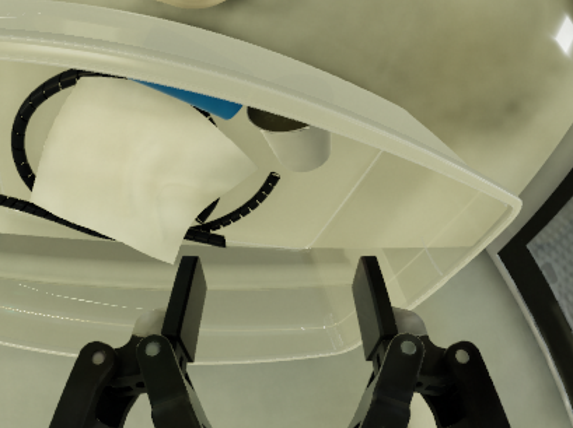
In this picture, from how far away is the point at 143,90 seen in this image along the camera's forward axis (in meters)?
0.152

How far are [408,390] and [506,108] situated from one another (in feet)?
0.937

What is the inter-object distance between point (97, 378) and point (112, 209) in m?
0.153

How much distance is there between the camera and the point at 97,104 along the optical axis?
5.84 inches

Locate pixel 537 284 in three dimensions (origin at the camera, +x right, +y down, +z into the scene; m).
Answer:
(0.381, 0.107, 0.358)

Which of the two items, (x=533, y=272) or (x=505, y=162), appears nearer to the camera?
(x=505, y=162)

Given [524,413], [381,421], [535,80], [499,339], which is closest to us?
[381,421]

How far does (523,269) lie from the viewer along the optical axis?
0.386 m

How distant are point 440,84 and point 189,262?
217mm

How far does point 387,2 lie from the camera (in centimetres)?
15.4

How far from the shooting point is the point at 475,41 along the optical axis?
181 mm

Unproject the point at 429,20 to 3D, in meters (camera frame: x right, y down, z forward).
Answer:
(0.097, -0.129, 0.166)

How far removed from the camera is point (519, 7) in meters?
0.160

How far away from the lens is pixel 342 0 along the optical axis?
0.150 meters

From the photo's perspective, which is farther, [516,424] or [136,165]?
[516,424]

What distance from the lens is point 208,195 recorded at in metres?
0.218

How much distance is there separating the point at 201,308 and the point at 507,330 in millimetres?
427
